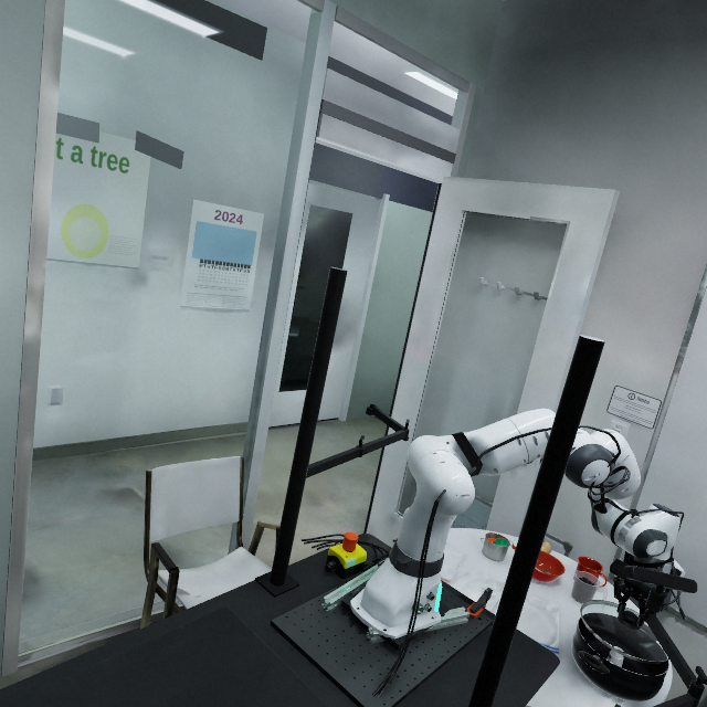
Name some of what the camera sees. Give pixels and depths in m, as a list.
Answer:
- white chair (166, 516): 2.248 m
- yellow emergency stop box (343, 567): 1.405 m
- measuring cup (587, 593): 1.886 m
- small silver pot (497, 555): 2.062 m

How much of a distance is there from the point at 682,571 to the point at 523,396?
111.8cm

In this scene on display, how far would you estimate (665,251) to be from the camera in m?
2.280

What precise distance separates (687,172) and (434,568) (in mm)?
1937

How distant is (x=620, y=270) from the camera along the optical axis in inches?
94.87

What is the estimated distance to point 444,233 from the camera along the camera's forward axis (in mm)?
2860

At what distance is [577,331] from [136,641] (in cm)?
199.3

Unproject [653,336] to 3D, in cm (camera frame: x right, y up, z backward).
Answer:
(125.8, 7.2, -231.7)

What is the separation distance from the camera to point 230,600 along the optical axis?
1251 millimetres

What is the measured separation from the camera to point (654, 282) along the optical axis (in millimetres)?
2312

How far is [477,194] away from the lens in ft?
8.889

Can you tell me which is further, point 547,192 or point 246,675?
point 547,192

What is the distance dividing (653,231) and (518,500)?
1.311 meters

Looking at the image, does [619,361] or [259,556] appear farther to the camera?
[259,556]

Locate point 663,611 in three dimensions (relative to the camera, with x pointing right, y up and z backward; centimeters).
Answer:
(129.0, -107.4, -230.0)

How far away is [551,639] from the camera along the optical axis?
1692mm

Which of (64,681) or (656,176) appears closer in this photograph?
(64,681)

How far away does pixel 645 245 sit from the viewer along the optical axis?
233.5 centimetres
